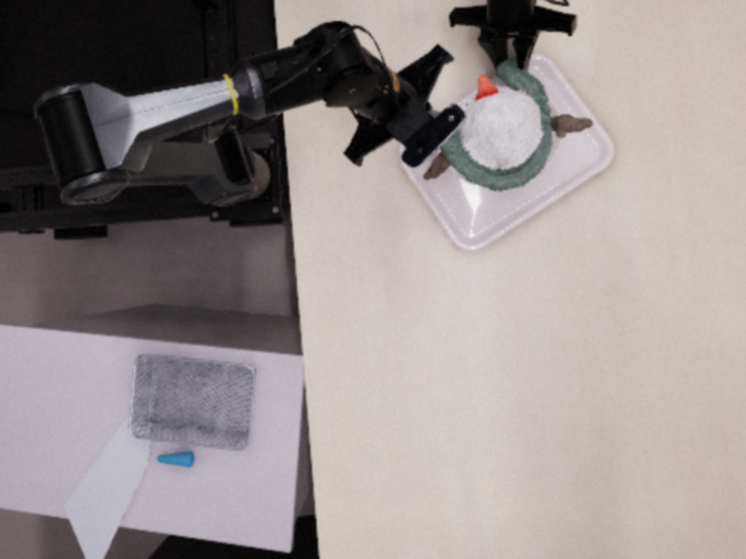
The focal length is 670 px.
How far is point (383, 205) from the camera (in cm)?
101.1
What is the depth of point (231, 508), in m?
1.06
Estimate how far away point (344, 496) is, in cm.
99.7
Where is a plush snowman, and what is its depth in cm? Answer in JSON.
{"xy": [511, 124], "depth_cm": 80.0}
